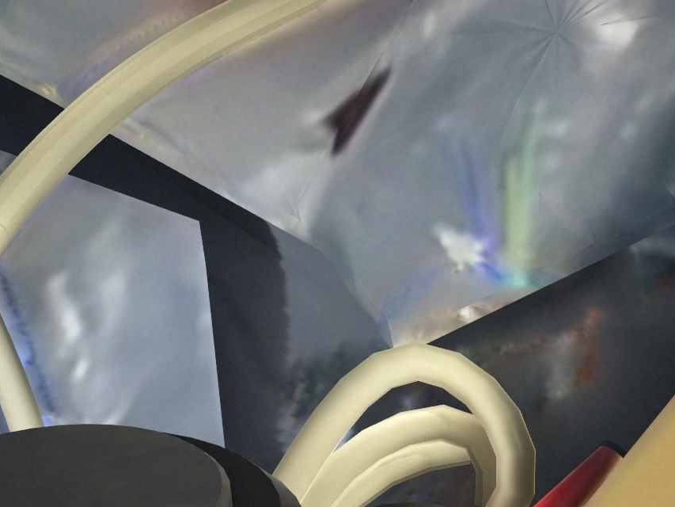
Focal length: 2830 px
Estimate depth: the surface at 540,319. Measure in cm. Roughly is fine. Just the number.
56
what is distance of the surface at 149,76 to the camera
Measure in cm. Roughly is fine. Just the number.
54
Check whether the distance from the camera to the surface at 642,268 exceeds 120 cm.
No.
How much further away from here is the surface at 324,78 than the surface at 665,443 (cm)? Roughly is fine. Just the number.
9
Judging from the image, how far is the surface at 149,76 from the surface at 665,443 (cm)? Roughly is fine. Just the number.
13
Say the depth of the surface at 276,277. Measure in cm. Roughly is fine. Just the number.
58
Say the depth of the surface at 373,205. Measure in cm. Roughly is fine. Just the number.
54
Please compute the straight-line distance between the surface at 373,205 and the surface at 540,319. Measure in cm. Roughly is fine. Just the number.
4
